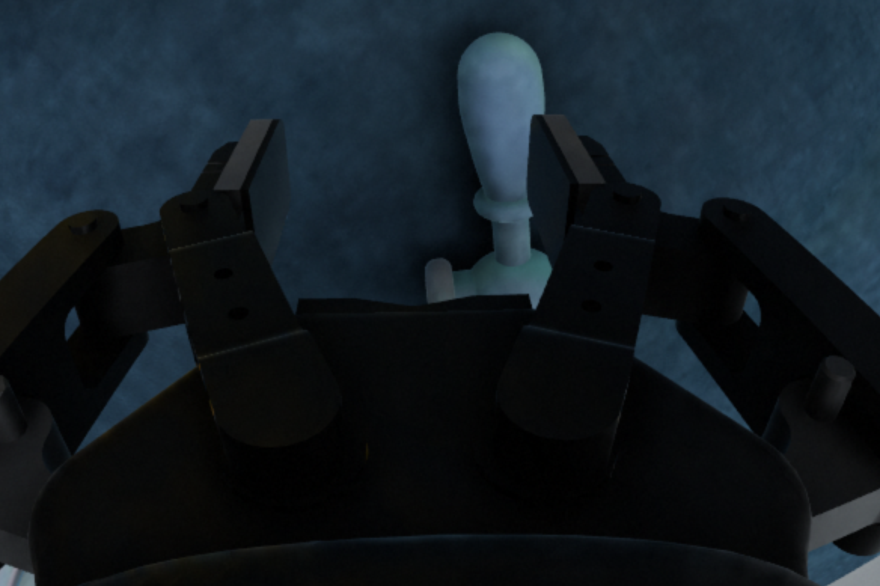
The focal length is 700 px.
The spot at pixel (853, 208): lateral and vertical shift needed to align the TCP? Right: 220 millimeters and down: 78 millimeters
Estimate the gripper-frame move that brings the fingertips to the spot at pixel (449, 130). Right: 17 millimeters, down: 39 millimeters and forward: 114 millimeters
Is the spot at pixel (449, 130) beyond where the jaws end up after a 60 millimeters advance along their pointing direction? Yep
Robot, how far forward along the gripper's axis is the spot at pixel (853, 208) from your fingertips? 117 millimeters
